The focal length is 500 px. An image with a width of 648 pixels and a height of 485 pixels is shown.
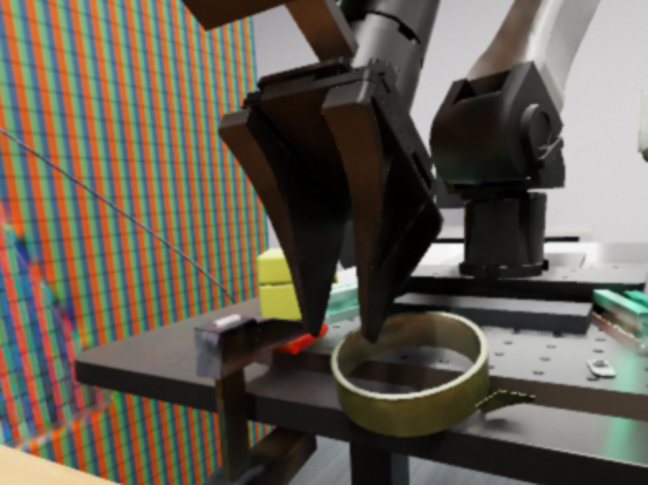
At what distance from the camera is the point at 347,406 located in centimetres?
24.1

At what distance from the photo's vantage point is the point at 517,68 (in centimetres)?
36.3

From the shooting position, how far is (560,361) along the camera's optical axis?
0.270 m

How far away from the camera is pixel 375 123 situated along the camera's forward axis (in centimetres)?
21.5

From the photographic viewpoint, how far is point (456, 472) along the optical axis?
164.5cm

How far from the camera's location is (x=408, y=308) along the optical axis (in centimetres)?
37.9

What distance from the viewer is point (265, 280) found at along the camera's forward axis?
0.458 meters

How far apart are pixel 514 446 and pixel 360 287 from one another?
0.101m

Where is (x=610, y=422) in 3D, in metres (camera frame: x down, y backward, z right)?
(0.085, -0.219, 0.134)

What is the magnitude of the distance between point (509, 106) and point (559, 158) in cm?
6.2

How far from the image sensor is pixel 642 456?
0.189 metres

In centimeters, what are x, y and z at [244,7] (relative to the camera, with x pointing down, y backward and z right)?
(-10.1, -23.7, -3.4)

